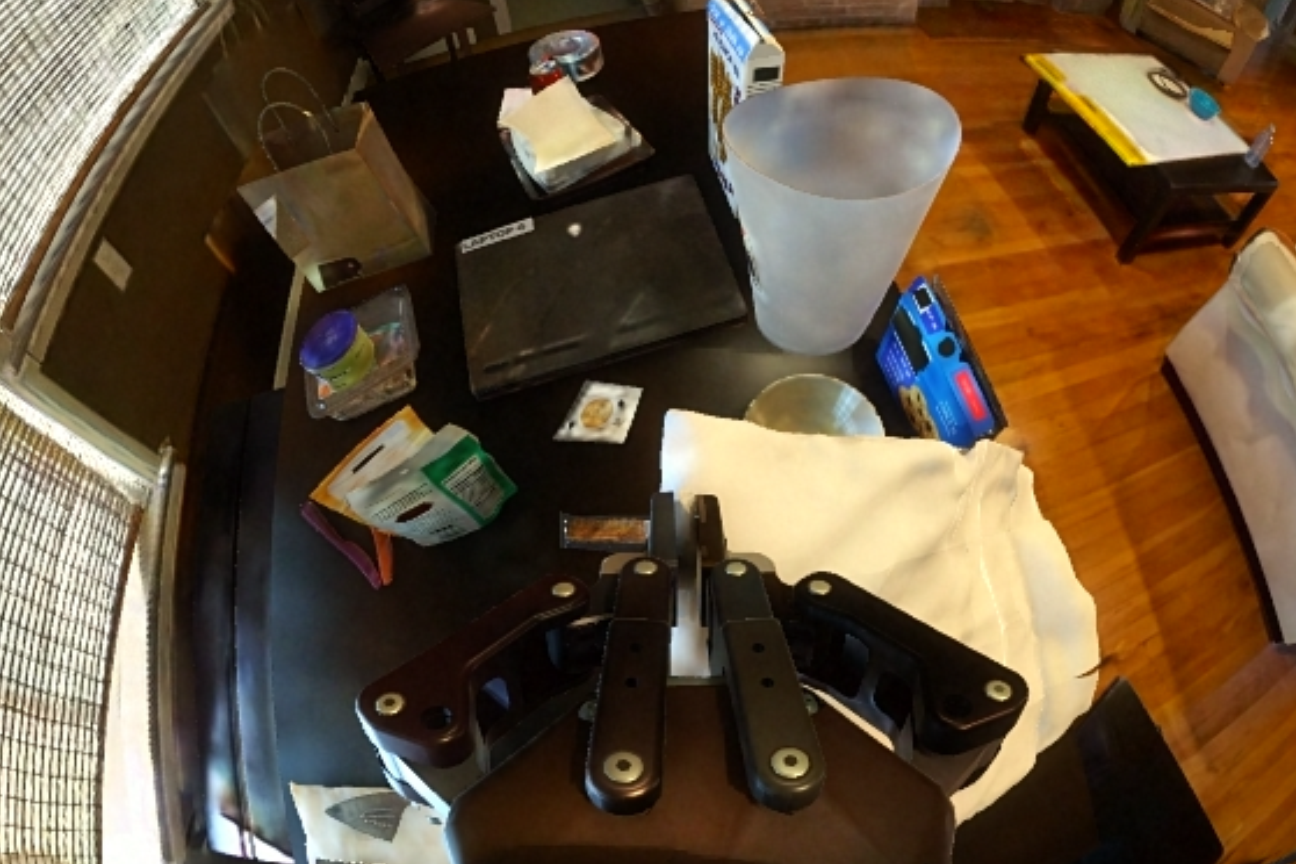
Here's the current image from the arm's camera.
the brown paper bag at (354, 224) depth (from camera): 81.4 cm
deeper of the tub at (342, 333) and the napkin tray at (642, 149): The napkin tray
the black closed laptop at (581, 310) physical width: 38.9 cm
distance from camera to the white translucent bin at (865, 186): 70.6 cm
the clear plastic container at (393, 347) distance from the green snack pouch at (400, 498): 29.4 cm
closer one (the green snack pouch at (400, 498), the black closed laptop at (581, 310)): The green snack pouch
